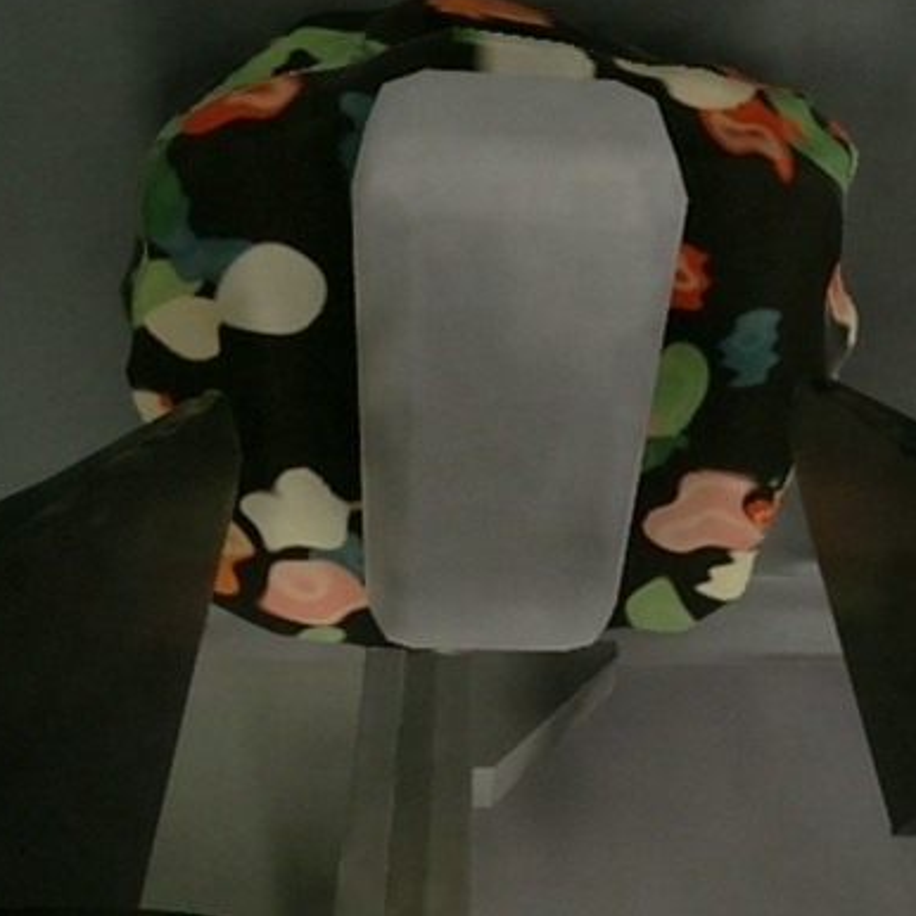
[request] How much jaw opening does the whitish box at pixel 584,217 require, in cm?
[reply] 3.8
